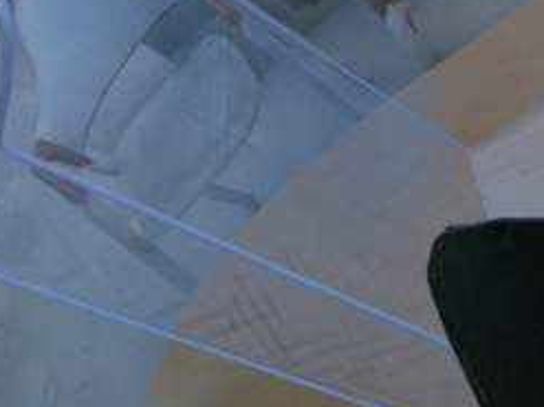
Input: camera to point x=492, y=368 distance pls
Give it in millimetres. Spell it out.
Output: ninety-seven millimetres
Input: What distance separates point x=516, y=225 from the camera (millimetres)? Spell it out.
Output: eighty-six millimetres
Input: What's the z-distance of point x=490, y=309 from the camera (millimetres)? Spell it out.
Output: ninety-six millimetres
Input: Point x=485, y=304 is how far from the camera (millimetres)? Spell it out.
Output: ninety-seven millimetres
Input: Calculate the distance from point x=516, y=225 to point x=490, y=309. Give it in millimetres. Spell it out.
Output: sixteen millimetres
Input: Point x=485, y=304 and point x=492, y=368: distance (millimetres)? Spell it out.
Output: nine millimetres
